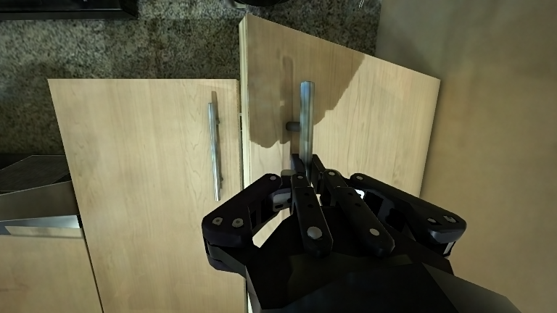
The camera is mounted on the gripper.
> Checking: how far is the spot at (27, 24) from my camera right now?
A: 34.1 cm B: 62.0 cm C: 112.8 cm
B
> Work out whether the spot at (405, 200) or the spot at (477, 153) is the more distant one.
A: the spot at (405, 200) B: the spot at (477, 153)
B
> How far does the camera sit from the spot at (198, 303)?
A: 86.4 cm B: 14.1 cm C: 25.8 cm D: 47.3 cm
D
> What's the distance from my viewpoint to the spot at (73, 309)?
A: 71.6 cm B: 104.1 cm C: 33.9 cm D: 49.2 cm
D
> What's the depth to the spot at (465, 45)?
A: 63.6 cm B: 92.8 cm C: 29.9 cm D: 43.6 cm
C
